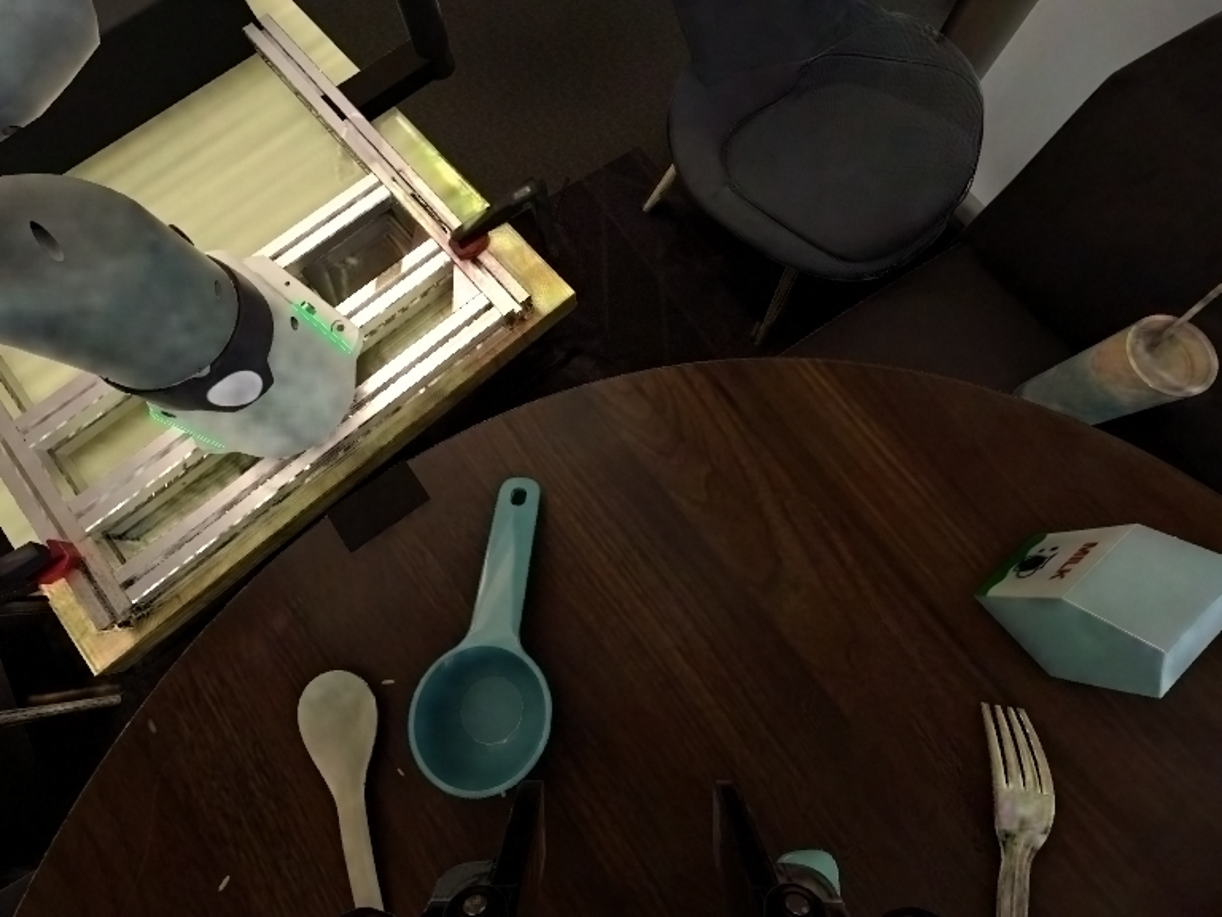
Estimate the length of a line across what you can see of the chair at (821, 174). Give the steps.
Physical size ≈ 63.9 cm
Edge pixels: (670, 152), (965, 195)
Apparent size = √((965 − 670)² + (195 − 152)²) = 298 px
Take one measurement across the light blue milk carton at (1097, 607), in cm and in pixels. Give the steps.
Physical size ≈ 7.4 cm
Edge pixels: (1083, 682), (1114, 527)
Apparent size = √((1114 − 1083)² + (682 − 527)²) = 158 px
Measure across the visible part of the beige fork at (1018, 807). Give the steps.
Physical size ≈ 2.6 cm
Edge pixels: (994, 810), (1054, 805)
Apparent size = √((1054 − 994)² + (810 − 805)²) = 60 px
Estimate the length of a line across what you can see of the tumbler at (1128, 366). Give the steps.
Physical size ≈ 13.2 cm
Edge pixels: (1114, 334), (1147, 409)
Apparent size = √((1147 − 1114)² + (409 − 334)²) = 82 px
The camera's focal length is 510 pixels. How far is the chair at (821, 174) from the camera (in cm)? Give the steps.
Distance = focal length × physical size ÷ apparent size = 510 × 63.9 ÷ 298 = 109.4 cm
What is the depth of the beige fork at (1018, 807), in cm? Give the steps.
Distance = focal length × physical size ÷ apparent size = 510 × 2.6 ÷ 60 = 22.1 cm
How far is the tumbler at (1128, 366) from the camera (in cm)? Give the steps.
Distance = focal length × physical size ÷ apparent size = 510 × 13.2 ÷ 82 = 82.1 cm
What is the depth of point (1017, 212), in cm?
102.1
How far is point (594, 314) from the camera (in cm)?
149.4
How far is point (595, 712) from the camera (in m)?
0.26
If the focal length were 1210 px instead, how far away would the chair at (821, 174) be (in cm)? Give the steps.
Distance = focal length × physical size ÷ apparent size = 1210 × 63.9 ÷ 298 = 259.5 cm
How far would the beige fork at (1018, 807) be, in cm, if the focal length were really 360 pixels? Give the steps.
Distance = focal length × physical size ÷ apparent size = 360 × 2.6 ÷ 60 = 15.6 cm
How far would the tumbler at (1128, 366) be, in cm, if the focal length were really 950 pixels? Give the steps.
Distance = focal length × physical size ÷ apparent size = 950 × 13.2 ÷ 82 = 152.9 cm
